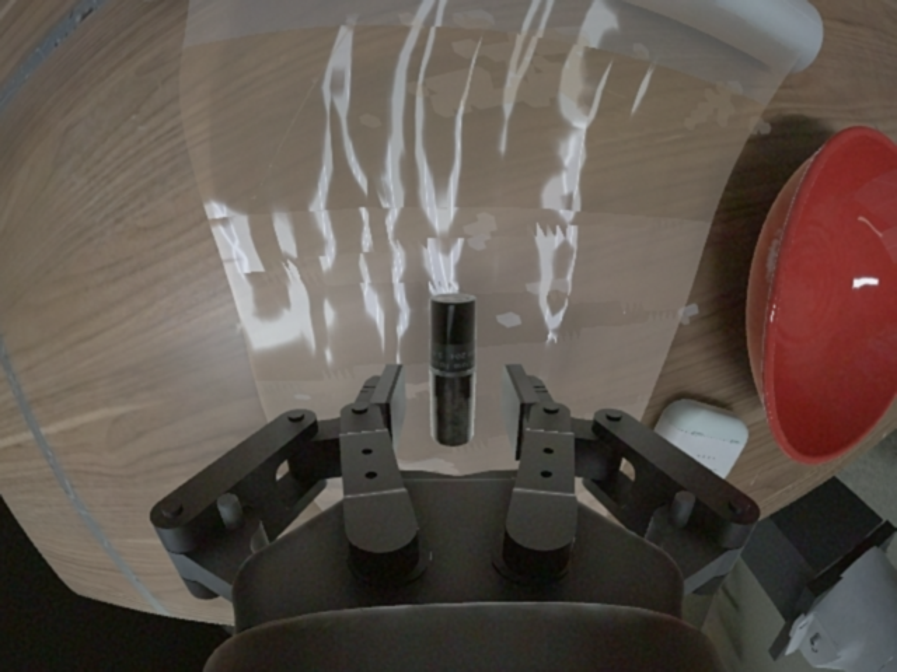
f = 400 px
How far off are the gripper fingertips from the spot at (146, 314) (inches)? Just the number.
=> 6.3
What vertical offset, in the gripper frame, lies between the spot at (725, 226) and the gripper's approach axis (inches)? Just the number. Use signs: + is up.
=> +2.8
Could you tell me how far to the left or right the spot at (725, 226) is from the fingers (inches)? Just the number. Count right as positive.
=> +5.1
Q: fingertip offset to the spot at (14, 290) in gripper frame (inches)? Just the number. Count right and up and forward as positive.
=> [-11.8, +2.0, +0.7]
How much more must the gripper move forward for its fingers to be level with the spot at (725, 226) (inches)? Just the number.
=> 0.8
